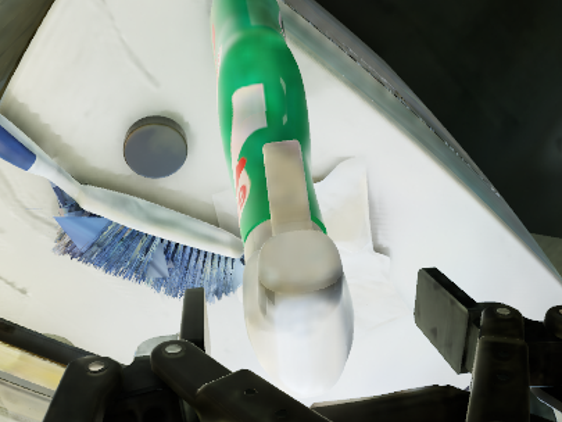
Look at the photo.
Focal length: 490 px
What's the straight-line gap from fingertip to the dark round cap at <150, 140>? Roughly is fine.
Answer:
That's about 9 inches.
How far is it from the fingertips to pixel <35, 274>? Roughly is fine.
Answer:
The fingertips are 14 inches from pixel <35, 274>.
